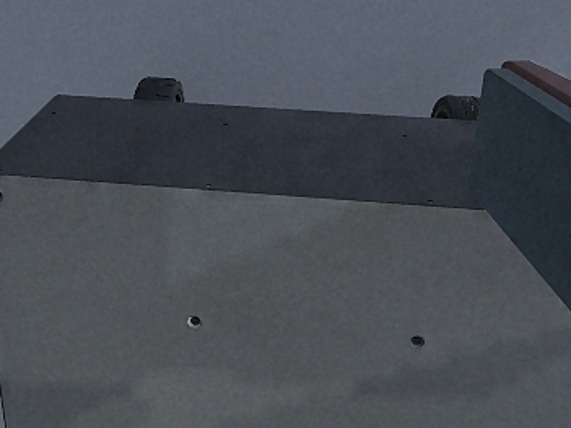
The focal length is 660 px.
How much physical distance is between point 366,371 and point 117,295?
8.84 inches

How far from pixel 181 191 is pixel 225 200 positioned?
3.5 cm

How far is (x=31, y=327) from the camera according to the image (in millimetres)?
578

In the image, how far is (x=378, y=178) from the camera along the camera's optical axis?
546 millimetres

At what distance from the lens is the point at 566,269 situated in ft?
0.255

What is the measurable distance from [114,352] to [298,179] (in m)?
0.229

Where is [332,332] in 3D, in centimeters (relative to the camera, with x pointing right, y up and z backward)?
(3.9, -9.9, -57.2)

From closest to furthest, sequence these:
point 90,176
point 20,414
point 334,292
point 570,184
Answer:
point 570,184 → point 90,176 → point 334,292 → point 20,414

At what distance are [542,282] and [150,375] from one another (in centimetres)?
34.0

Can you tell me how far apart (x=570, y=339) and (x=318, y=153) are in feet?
0.830

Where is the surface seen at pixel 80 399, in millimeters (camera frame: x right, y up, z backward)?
(-192, -173, -617)

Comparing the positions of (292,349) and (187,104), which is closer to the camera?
(292,349)

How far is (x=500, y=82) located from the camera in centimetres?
9.2

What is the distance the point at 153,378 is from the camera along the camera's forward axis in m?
0.602

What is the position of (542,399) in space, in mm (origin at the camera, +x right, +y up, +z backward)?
(217, -157, -600)

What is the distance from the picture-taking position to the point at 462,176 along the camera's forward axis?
56.0cm

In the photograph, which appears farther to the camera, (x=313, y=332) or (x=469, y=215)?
(x=313, y=332)

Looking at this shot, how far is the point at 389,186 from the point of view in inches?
21.02

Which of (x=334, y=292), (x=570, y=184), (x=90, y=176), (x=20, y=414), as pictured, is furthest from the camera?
(x=20, y=414)

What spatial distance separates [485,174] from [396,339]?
1.612 ft

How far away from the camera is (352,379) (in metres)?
0.596

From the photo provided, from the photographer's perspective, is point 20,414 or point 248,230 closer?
point 248,230

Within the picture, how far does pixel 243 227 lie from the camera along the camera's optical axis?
0.524 meters
